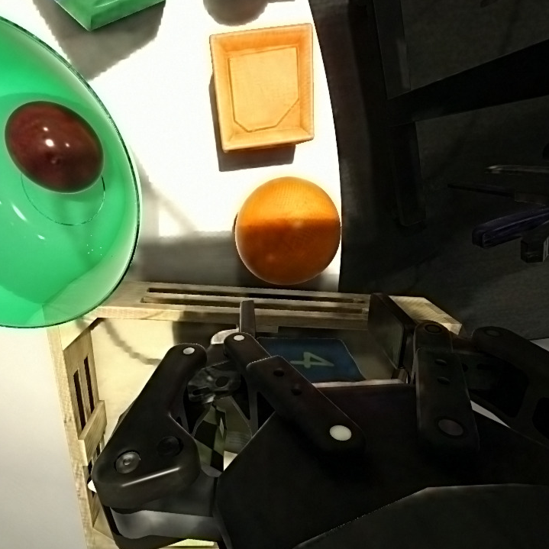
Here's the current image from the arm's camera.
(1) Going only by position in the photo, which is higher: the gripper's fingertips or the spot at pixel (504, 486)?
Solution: The gripper's fingertips
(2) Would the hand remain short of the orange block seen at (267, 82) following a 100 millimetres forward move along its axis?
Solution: No
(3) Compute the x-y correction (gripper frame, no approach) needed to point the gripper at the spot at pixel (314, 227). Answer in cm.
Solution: Right: 0.7 centimetres, then up: 3.6 centimetres
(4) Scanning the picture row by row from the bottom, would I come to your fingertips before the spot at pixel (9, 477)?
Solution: No
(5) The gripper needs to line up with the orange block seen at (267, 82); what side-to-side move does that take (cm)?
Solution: Left: 2.2 centimetres
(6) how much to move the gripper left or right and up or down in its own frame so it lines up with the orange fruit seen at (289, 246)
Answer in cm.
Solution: Left: 0.8 centimetres, then up: 2.5 centimetres
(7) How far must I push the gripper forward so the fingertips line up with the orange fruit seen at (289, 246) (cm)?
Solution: 3.4 centimetres
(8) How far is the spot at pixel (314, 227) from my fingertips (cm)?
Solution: 5.1 centimetres
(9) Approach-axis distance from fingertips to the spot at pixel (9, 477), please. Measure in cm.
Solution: 9.2 centimetres
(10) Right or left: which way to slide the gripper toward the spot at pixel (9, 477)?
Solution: Left
